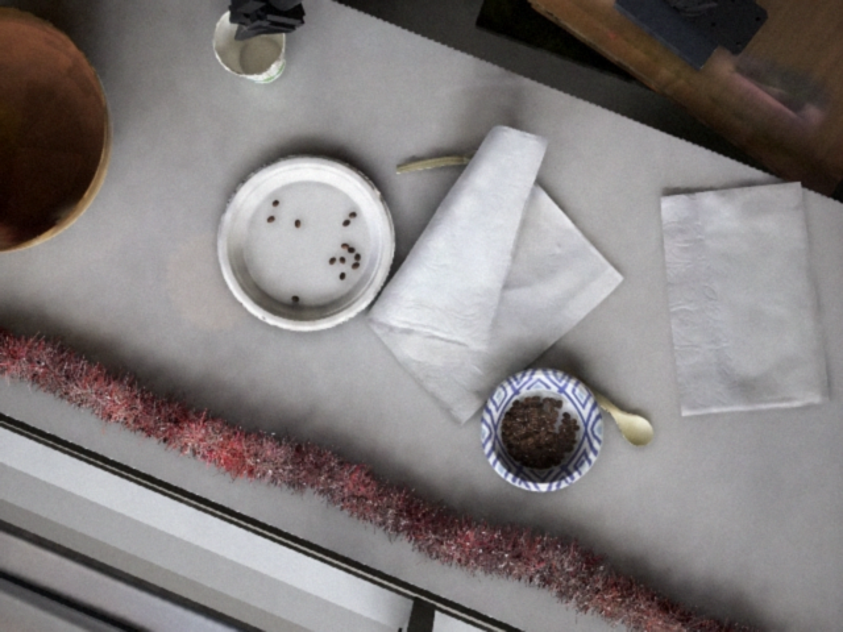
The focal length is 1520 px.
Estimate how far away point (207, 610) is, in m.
1.884
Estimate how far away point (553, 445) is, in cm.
191.0
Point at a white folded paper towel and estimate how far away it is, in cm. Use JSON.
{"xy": [470, 303], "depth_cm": 191.5}
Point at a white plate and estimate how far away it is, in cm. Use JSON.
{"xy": [253, 266], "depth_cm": 193.8}
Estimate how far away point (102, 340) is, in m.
1.942
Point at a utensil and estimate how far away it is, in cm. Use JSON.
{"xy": [419, 166], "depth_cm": 193.1}
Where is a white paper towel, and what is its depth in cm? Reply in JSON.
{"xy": [755, 329], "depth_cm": 191.3}
